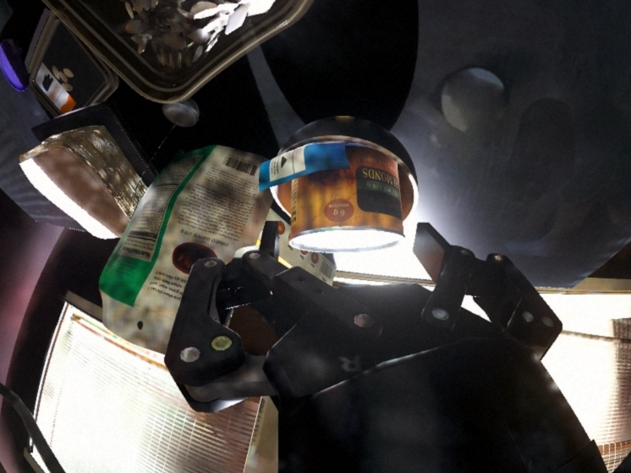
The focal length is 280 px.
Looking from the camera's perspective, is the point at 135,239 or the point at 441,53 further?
the point at 135,239

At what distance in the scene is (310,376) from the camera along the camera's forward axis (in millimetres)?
66

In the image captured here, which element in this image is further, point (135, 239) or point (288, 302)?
point (135, 239)

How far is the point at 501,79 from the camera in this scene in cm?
14.6

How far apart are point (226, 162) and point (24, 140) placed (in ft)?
1.653

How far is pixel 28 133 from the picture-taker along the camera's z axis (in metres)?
0.280

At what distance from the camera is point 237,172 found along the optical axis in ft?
0.829

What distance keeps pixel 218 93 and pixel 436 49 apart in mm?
181

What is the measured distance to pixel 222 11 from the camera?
11.2 cm

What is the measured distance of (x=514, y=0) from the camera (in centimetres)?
9.4

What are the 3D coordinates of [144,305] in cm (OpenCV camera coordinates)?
(-13.2, 5.3, 18.0)

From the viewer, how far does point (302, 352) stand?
7.3 cm

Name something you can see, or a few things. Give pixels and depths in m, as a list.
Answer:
- bowl (331, 131): 0.161 m
- blue strip (288, 162): 0.162 m

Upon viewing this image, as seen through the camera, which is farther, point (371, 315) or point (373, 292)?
point (373, 292)

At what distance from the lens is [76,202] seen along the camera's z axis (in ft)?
0.864

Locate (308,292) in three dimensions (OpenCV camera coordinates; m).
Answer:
(-0.002, 0.018, 0.088)

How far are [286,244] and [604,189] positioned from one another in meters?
0.408
